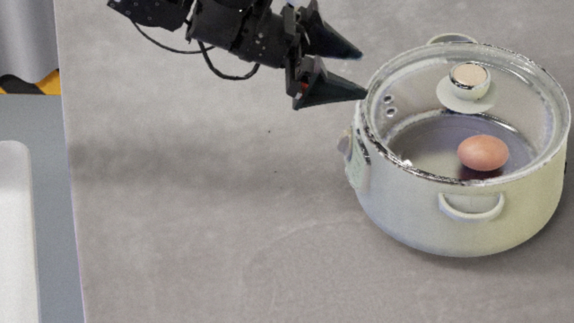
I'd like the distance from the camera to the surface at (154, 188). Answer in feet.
5.6 feet
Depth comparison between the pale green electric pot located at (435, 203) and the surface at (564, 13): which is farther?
the surface at (564, 13)
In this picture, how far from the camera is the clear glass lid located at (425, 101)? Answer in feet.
5.1 feet
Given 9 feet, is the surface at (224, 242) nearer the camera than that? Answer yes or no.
yes
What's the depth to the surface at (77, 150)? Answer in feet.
5.7 feet
